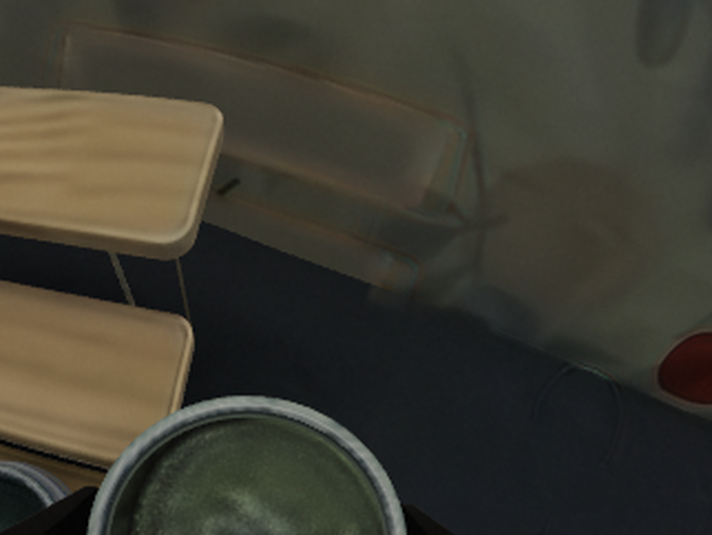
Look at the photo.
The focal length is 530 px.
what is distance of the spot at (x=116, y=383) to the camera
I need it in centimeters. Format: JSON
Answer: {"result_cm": 15.7}
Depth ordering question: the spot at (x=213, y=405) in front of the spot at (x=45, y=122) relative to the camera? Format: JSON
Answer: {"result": true}
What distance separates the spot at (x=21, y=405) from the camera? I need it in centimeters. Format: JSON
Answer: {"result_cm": 14.6}
